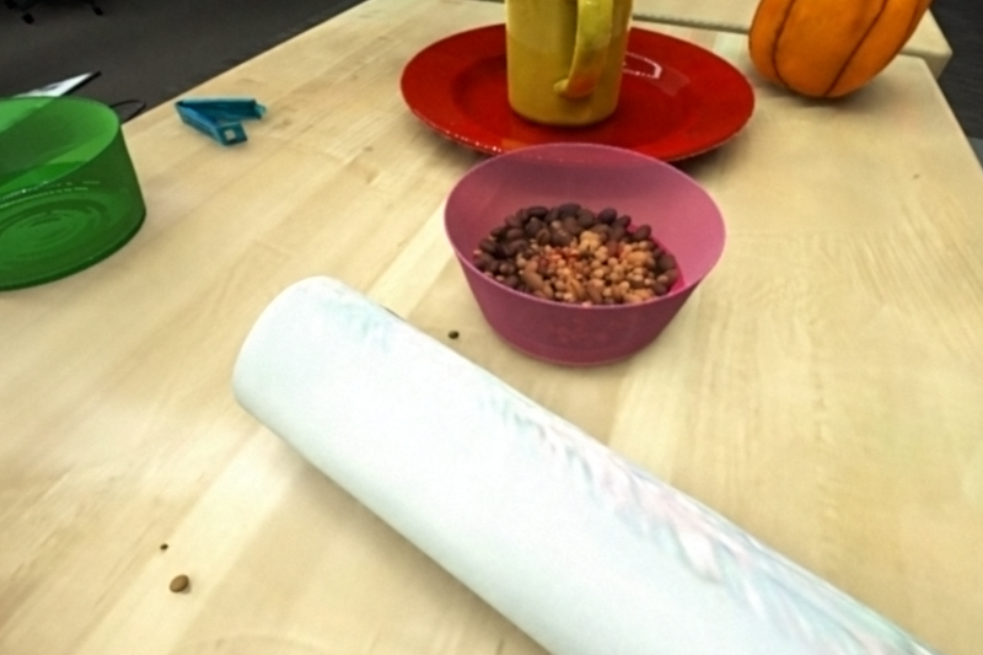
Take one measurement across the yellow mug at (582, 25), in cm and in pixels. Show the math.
True span ≈ 8.1 cm
Edges: (506, 25), (630, 25)
Span in pixels = 630 - 506 = 124 px
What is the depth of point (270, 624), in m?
0.148
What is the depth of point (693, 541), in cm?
11.4
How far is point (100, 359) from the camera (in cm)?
21.3
